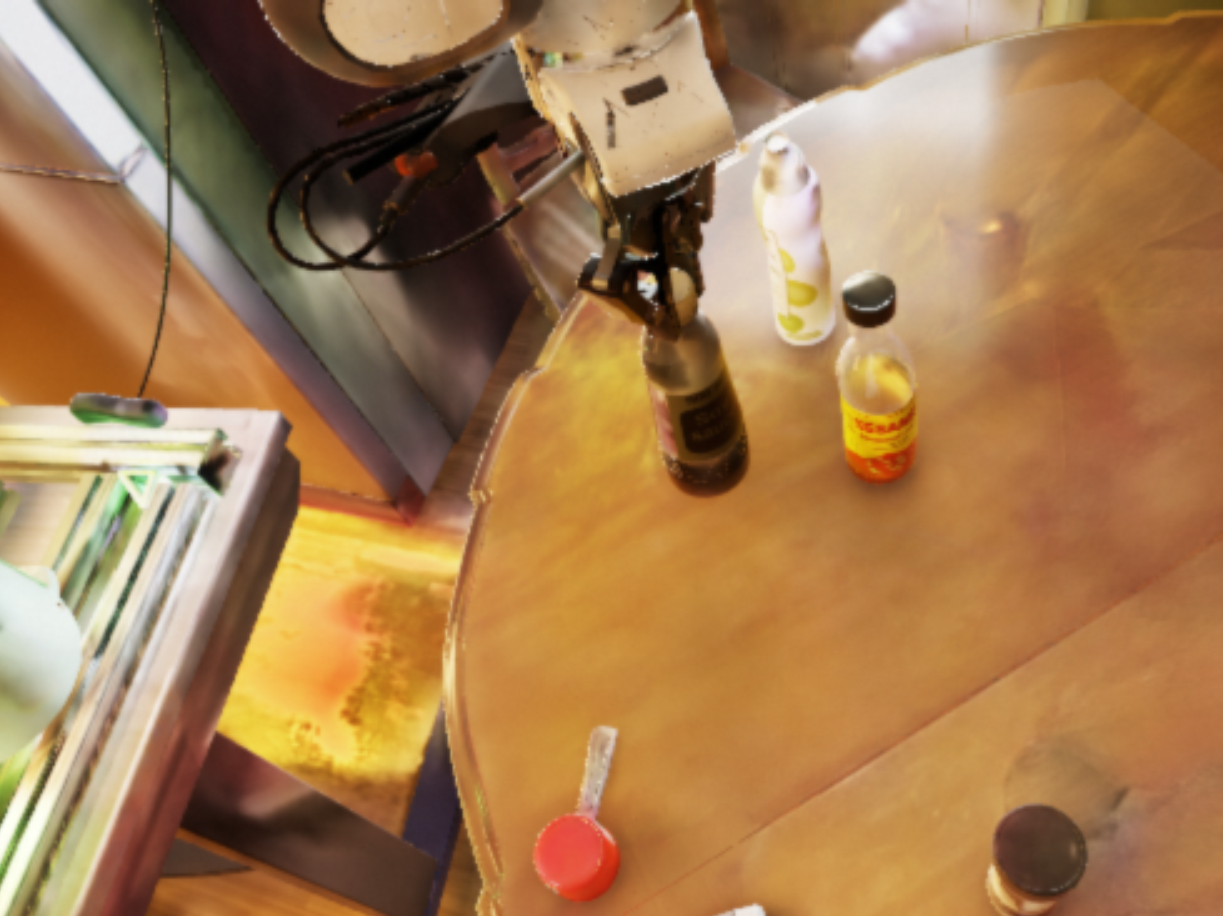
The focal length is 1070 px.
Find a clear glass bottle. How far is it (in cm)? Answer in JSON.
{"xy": [866, 391], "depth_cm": 74.8}
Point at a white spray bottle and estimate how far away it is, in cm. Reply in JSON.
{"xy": [781, 173], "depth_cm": 77.9}
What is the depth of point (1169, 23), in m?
1.062
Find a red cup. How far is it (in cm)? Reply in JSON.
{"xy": [578, 852], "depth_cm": 71.1}
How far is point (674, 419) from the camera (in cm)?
74.6
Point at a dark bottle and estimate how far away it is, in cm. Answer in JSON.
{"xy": [714, 441], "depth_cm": 76.9}
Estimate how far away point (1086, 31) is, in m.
1.076
